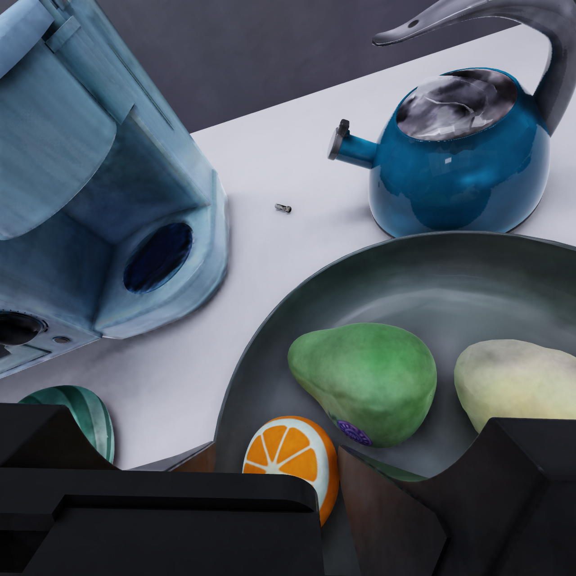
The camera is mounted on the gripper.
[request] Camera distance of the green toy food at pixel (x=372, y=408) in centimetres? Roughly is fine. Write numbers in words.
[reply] thirteen centimetres
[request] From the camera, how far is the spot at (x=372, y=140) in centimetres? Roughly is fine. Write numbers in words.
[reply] thirty-one centimetres
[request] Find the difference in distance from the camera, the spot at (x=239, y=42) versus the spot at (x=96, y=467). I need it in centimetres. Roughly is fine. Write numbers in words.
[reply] seventy-three centimetres
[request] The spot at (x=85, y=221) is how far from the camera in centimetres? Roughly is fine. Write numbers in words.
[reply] twenty-nine centimetres
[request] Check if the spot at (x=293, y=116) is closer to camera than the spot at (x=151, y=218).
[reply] no
